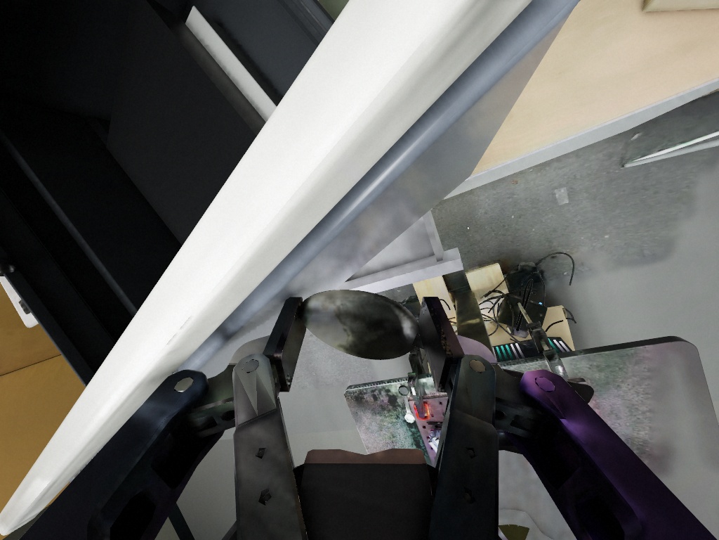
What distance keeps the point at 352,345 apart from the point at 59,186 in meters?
0.400

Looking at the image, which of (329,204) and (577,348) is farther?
(577,348)

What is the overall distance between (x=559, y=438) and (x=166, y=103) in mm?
429

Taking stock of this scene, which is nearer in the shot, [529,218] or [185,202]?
[185,202]

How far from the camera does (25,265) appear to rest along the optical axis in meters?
0.227

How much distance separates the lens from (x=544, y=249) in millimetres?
1072

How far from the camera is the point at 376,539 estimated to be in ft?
0.165

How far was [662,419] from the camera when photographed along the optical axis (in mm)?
391

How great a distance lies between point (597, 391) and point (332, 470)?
552mm

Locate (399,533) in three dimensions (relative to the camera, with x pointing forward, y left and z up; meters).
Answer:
(0.051, -0.008, -0.054)

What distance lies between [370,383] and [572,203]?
1.080 meters

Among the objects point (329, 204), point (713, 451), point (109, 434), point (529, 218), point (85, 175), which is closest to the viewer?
point (329, 204)

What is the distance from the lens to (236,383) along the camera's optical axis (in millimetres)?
78

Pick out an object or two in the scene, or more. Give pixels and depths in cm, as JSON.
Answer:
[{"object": "spoon", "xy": [365, 314], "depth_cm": 12.9}, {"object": "light grey bar", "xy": [255, 96], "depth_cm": 29.4}]

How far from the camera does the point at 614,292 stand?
1.025m

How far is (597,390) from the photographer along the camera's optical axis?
412 mm

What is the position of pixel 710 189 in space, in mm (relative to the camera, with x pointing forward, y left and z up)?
(872, -1228, 281)

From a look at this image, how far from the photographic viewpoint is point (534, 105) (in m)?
0.296
